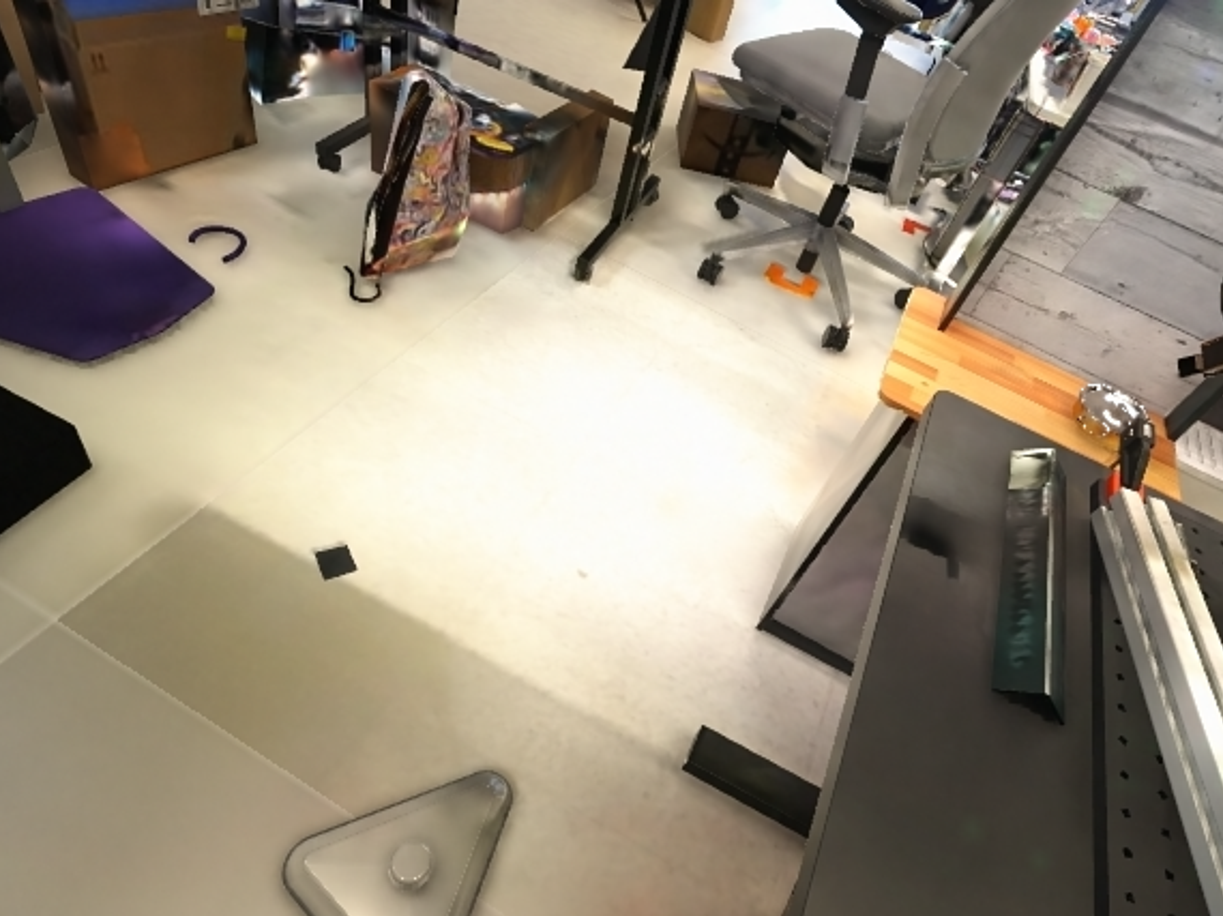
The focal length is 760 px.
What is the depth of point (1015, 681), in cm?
50.5
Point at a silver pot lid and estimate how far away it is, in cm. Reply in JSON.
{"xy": [1101, 402], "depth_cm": 98.0}
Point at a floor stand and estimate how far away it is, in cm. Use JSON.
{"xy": [449, 859], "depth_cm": 96.6}
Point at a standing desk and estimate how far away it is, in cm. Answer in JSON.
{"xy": [640, 146], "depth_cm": 181.7}
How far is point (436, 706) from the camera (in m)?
1.12
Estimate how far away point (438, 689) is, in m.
1.14
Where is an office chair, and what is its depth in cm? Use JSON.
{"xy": [878, 146], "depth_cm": 171.2}
